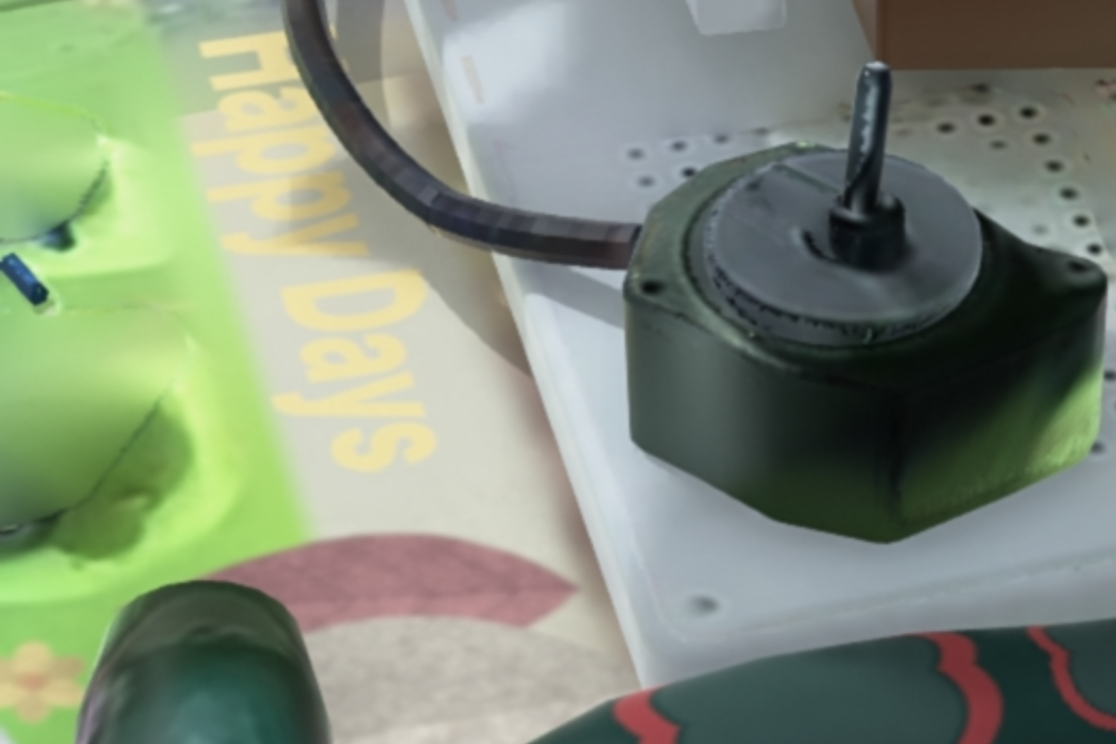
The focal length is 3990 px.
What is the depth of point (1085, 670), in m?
0.447
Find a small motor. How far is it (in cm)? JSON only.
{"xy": [764, 381], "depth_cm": 46.3}
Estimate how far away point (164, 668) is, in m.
0.440
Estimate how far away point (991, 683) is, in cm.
44.3
